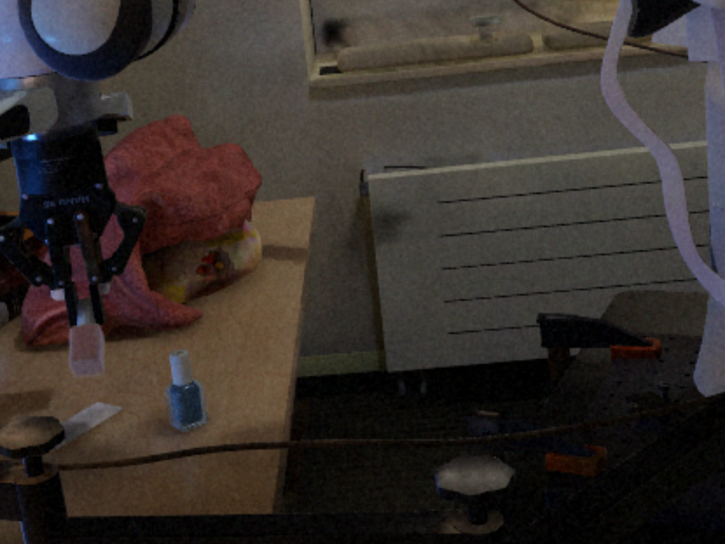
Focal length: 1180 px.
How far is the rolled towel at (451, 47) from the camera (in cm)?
266.1
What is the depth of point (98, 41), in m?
0.84
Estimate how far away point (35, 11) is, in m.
0.84
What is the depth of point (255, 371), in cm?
115.3
